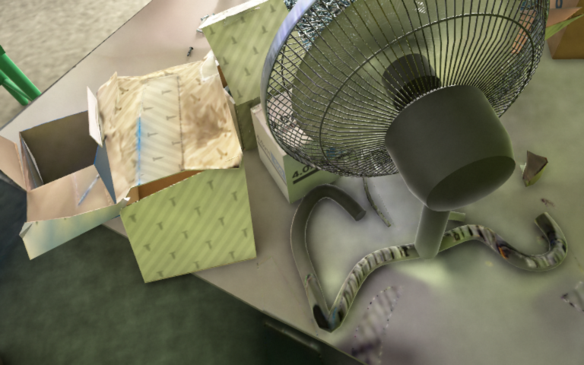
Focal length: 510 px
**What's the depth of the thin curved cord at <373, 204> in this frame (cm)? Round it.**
67 centimeters.

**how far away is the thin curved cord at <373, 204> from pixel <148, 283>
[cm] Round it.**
31 centimeters.

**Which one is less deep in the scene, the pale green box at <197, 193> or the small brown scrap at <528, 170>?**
The pale green box.

